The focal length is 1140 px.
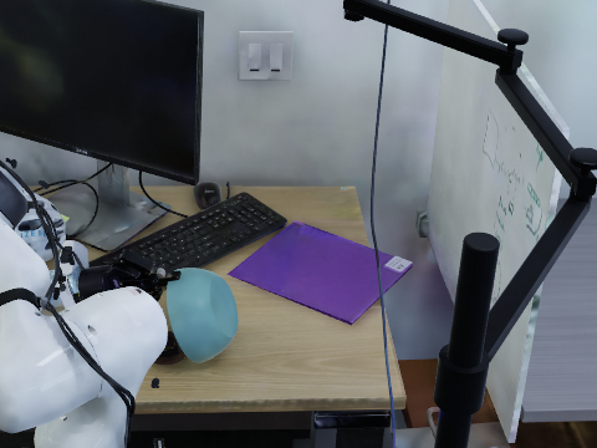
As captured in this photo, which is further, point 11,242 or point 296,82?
point 296,82

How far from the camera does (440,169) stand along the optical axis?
8.060 ft

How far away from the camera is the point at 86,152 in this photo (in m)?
2.304

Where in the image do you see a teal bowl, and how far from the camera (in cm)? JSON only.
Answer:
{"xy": [203, 320], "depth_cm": 193.3}

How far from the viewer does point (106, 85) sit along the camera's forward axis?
221.6 centimetres

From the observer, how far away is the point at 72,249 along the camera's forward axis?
200.1 cm

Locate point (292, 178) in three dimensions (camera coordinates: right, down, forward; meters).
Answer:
(-0.013, -0.105, 2.648)

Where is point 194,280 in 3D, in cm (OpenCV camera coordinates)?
(-17.8, 9.7, 196.0)

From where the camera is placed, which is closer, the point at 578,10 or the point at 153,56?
the point at 153,56

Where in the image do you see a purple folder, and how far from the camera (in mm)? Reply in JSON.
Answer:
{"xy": [316, 276], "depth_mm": 2264}

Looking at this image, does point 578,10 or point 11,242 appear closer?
point 11,242

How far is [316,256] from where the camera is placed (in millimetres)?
2326

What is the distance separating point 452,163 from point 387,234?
1.398ft

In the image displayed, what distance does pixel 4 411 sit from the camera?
1.272 metres

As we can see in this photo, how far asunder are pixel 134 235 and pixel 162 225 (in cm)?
7.1

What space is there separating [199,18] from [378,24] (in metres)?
0.534

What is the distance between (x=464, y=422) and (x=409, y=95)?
167.4cm

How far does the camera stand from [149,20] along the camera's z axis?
211.2 cm

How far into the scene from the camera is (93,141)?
228.6 cm
